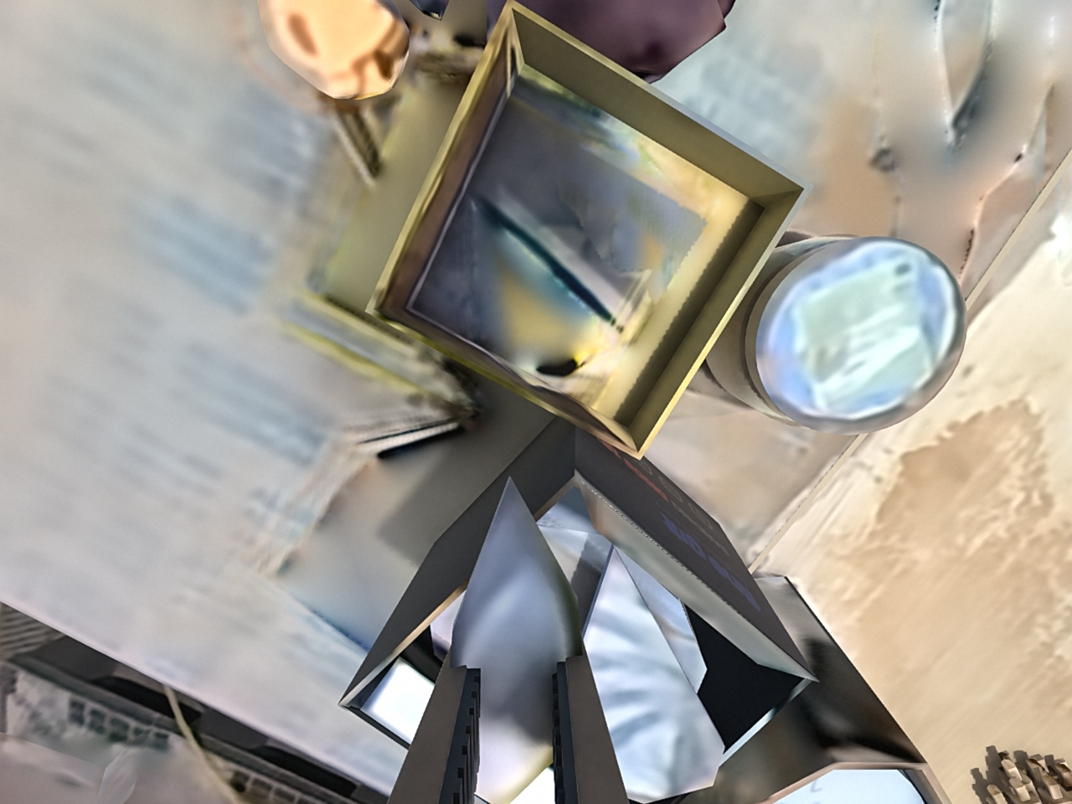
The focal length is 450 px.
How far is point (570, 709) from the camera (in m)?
0.09
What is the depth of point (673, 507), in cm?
21.0
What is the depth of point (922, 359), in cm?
17.4
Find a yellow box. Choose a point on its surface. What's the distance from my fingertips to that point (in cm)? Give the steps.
Where the fingertips would meet: pixel (518, 670), depth: about 11.0 cm
Yellow box: pixel (553, 209), depth: about 21.7 cm
Forward = object depth - fingertip depth = 21.7 - 11.0 = 10.7 cm
Right of the fingertips: about 1.3 cm
Down from the fingertips: about -16.0 cm
Total distance = sqrt(forward^2 + right^2 + down^2) = sqrt(10.7^2 + 1.3^2 + (-16.0)^2) = 19.3 cm
